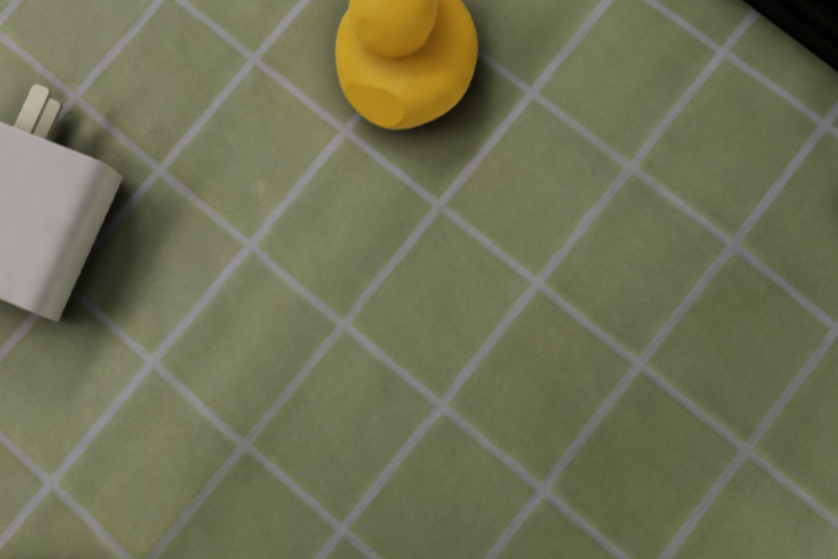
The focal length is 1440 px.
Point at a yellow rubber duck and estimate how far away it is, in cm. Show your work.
Pixel: (422, 40)
Opposite edges: (340, 23), (473, 70)
Span in the image = √((473 − 340)² + (70 − 23)²) = 141 px
True span ≈ 4.5 cm
Depth = focal length × true span / span in the image = 1440 × 4.5 / 141 = 46.0 cm
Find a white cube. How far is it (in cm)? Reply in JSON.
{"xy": [8, 240], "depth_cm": 44.2}
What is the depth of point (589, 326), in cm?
44.4
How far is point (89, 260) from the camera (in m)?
0.47
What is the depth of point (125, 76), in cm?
48.3
